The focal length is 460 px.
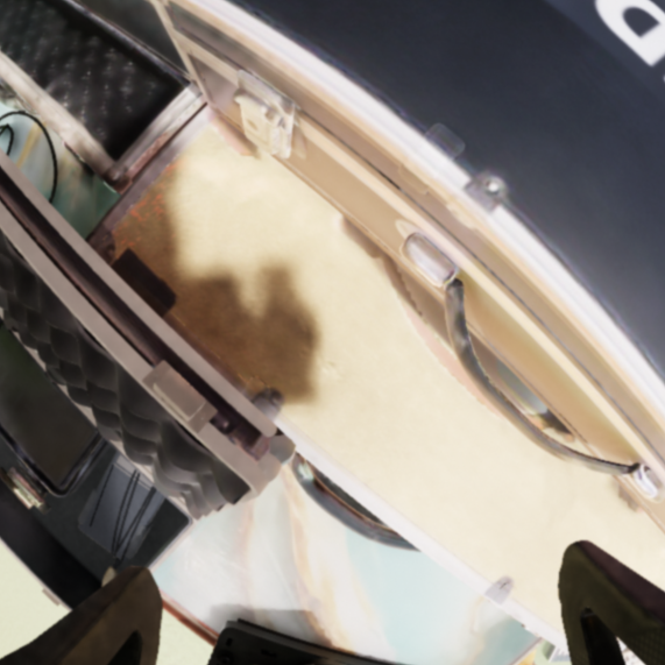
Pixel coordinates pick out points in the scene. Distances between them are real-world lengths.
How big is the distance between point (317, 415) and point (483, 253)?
137 mm

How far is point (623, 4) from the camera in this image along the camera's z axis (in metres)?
0.132

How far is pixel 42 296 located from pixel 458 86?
17.3 cm

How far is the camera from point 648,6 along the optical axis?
0.131 meters

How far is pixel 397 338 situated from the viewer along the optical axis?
253mm

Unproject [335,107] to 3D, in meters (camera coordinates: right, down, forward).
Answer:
(0.001, -0.073, 0.138)

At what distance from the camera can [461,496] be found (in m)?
0.252

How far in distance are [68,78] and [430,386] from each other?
0.320 meters

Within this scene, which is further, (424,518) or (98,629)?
(424,518)

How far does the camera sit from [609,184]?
133 mm

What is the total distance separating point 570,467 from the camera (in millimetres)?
253

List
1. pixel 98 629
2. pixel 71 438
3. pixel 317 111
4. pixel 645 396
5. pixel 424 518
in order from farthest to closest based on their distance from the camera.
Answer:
1. pixel 71 438
2. pixel 424 518
3. pixel 317 111
4. pixel 645 396
5. pixel 98 629

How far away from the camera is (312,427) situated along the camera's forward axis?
252 mm

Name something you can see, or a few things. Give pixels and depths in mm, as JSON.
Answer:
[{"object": "silver framed black case", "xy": [20, 231], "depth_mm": 152}]

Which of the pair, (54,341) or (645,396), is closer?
(645,396)

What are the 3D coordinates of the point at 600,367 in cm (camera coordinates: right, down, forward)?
(9.7, 1.2, 14.8)

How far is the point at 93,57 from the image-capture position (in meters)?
0.255

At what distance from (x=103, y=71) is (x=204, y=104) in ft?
0.267
